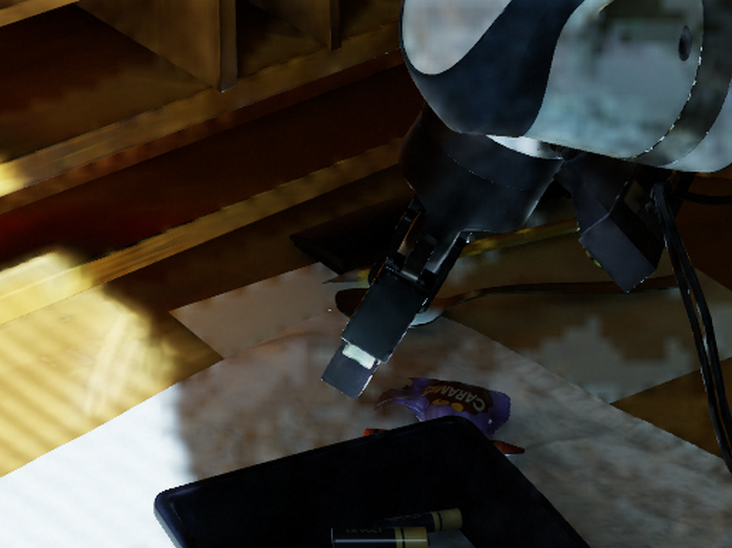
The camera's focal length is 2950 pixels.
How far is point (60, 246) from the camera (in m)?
1.70
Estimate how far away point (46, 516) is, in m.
1.49
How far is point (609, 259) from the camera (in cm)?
142.4
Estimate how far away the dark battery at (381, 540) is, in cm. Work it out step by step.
Real size ≈ 4.8 cm
Edge pixels: (332, 542), (429, 540)
Size in the image = sqrt((429 - 332)^2 + (542 - 540)^2) = 97 px
Depth = focal length * real size / size in the image = 2950 * 4.8 / 97 = 146.0 cm
